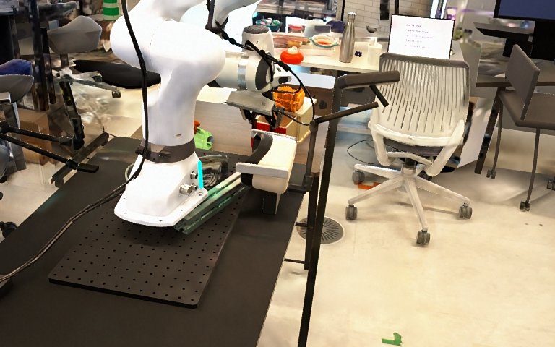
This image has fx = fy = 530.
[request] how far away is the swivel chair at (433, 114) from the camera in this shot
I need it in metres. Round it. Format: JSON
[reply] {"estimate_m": 2.4}
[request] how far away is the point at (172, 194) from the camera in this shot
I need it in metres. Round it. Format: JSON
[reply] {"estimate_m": 1.1}
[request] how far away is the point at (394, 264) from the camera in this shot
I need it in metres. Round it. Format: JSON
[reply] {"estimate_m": 2.4}
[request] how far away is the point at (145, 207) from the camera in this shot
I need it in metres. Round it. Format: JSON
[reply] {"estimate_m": 1.1}
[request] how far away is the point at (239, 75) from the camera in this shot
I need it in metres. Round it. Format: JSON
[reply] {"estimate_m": 1.3}
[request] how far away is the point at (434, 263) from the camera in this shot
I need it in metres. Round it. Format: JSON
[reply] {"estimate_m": 2.4}
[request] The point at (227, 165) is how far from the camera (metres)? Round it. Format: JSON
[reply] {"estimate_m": 1.4}
